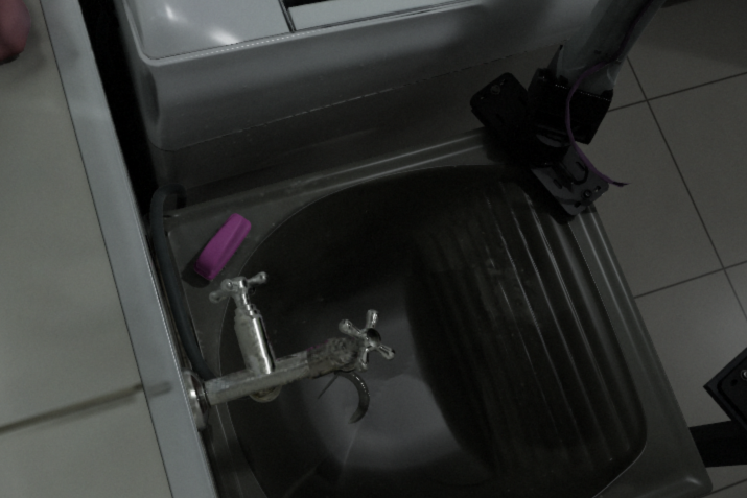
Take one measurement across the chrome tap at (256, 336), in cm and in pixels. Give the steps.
Actual size ≈ 9.3 cm
Edge pixels: (242, 299), (278, 393)
Size in pixels = √((278 - 242)² + (393 - 299)²) = 101 px
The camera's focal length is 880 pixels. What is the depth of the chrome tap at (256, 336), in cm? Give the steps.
Distance = focal length × actual size / size in pixels = 880 × 9.3 / 101 = 81.0 cm
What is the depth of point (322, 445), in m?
1.158
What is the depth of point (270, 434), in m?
1.117
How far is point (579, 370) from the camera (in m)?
1.083
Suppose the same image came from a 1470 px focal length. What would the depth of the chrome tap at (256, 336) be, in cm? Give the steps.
Distance = focal length × actual size / size in pixels = 1470 × 9.3 / 101 = 135.4 cm
